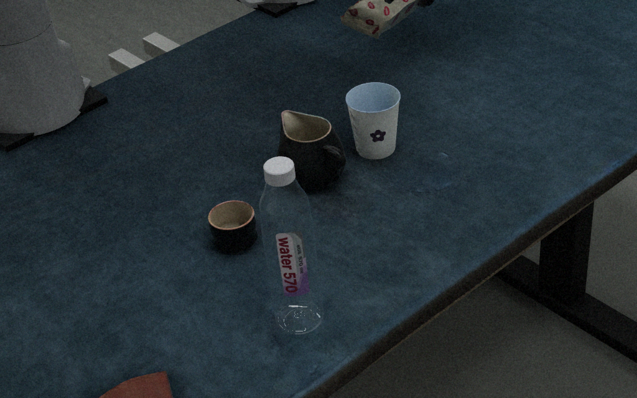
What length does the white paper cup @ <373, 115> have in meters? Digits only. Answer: 0.10
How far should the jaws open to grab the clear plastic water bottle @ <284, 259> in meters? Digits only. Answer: 0.05
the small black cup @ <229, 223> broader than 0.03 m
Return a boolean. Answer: true
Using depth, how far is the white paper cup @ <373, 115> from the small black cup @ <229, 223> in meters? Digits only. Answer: 0.23
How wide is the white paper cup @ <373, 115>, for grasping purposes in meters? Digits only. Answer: 0.06
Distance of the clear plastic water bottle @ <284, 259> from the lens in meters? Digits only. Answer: 1.09
